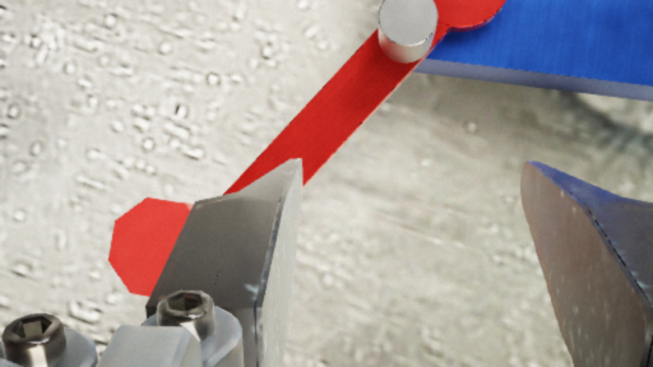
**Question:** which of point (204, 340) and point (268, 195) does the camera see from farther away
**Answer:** Point (268, 195)

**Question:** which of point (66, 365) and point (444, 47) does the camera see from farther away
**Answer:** Point (444, 47)

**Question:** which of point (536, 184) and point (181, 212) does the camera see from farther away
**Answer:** Point (181, 212)

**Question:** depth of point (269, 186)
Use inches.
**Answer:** 4.3 inches

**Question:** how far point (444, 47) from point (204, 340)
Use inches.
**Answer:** 6.9 inches

